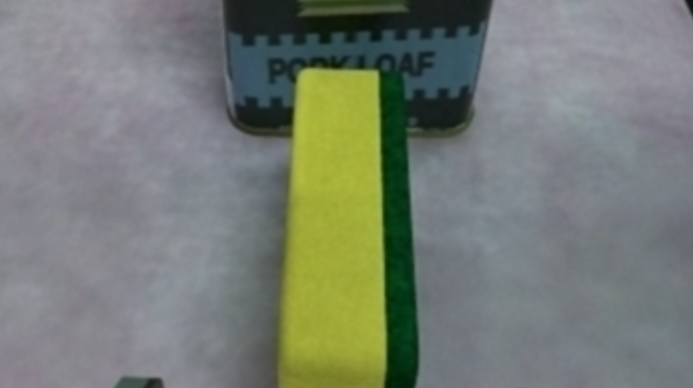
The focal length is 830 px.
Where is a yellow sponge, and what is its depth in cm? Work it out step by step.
Position in the image: (325, 283)
Edge pixels: (282, 279), (414, 279)
Size in the image = 414 - 282 = 132 px
True size ≈ 2.8 cm
Distance = focal length * true size / size in the image = 830 * 2.8 / 132 = 17.6 cm
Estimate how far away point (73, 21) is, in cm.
34.5
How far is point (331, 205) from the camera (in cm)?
19.1
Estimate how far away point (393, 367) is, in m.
0.167
